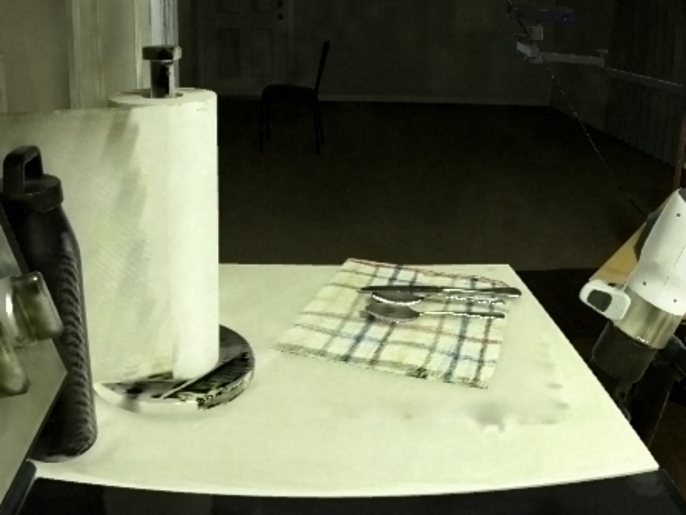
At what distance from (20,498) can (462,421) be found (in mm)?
408

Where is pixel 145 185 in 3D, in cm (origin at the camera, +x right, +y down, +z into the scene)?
(-17.1, -6.2, 55.3)

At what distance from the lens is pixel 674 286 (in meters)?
0.724

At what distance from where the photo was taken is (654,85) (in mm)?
1544

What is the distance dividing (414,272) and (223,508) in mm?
524

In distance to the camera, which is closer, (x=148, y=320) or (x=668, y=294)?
(x=148, y=320)

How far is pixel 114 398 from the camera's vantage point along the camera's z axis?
24.10 inches

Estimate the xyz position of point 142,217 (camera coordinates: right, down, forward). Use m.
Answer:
(-0.176, -0.034, 0.564)

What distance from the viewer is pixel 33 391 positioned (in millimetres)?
383

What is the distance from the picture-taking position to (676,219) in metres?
0.716

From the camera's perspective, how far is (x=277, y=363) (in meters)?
0.721

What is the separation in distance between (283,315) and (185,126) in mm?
338

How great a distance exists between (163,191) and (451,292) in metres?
0.467

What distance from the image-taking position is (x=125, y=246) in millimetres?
570

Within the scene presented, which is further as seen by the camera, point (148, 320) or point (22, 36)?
point (22, 36)

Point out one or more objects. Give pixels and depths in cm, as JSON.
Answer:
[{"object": "paper towel holder", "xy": [202, 391], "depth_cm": 62.9}]

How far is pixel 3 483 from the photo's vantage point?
0.321 meters
